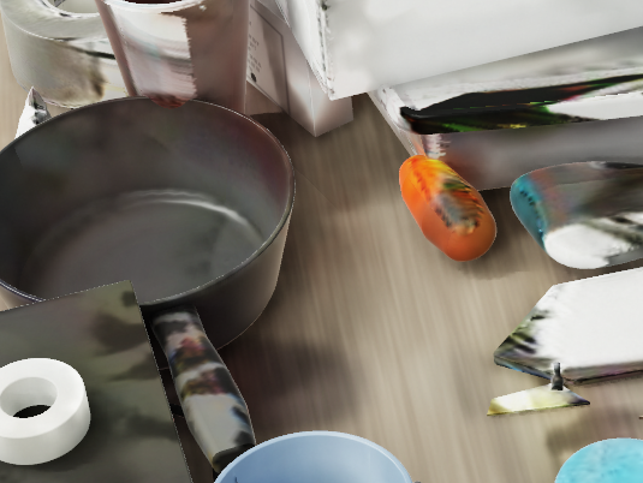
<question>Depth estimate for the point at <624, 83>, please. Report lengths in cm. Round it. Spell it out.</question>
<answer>one hundred twenty-nine centimetres</answer>
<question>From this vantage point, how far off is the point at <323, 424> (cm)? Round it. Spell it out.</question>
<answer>one hundred twenty-one centimetres</answer>
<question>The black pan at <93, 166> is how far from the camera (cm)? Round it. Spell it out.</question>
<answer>one hundred thirty-four centimetres</answer>
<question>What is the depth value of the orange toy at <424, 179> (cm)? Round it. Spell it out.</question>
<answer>one hundred thirty centimetres</answer>
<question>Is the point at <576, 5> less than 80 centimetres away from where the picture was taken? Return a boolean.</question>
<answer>false</answer>
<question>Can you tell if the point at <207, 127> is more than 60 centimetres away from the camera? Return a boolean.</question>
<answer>true</answer>
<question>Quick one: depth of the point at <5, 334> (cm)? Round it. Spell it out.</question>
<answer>one hundred seventeen centimetres</answer>
